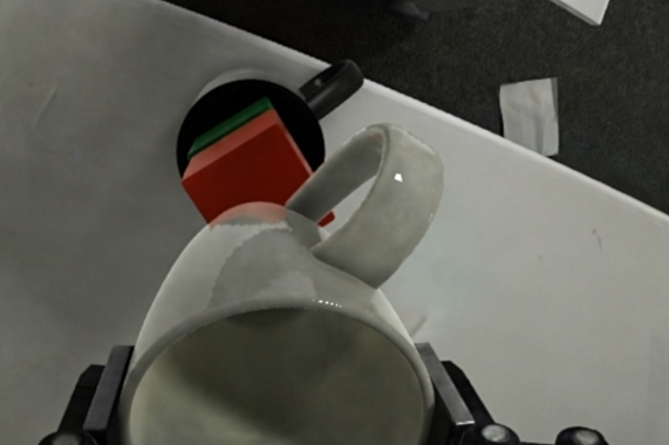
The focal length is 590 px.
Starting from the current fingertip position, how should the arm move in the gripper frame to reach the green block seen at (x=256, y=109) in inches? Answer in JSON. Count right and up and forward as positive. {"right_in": -0.1, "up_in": 1.7, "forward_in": 6.6}
